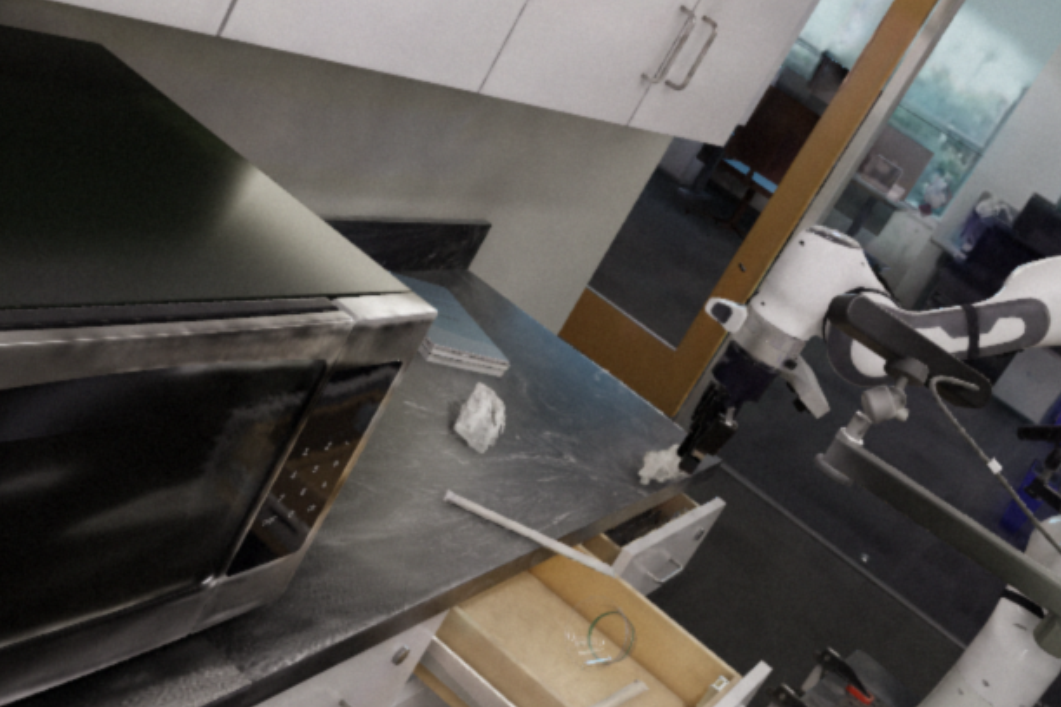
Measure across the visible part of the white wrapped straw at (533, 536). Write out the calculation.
Real span ~ 23.8 cm
Edges: (445, 495), (614, 574)
Apparent span = sqrt((614 - 445)**2 + (574 - 495)**2) = 187 px
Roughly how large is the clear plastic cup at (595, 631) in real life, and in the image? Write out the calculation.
Real span ~ 10.0 cm
Edges: (580, 601), (612, 665)
Apparent span = sqrt((612 - 580)**2 + (665 - 601)**2) = 72 px
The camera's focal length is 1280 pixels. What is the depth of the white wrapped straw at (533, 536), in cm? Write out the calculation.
Depth = focal length * real span / apparent span = 1280 * 23.8 / 187 = 162.9 cm
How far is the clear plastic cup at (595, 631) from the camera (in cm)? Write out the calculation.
Depth = focal length * real span / apparent span = 1280 * 10.0 / 72 = 177.8 cm
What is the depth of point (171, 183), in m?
1.016
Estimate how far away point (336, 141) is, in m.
1.838
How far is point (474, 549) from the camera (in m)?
1.495
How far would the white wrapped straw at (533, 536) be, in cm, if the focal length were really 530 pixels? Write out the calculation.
Depth = focal length * real span / apparent span = 530 * 23.8 / 187 = 67.5 cm
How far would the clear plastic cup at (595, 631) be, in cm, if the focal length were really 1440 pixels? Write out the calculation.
Depth = focal length * real span / apparent span = 1440 * 10.0 / 72 = 200.0 cm
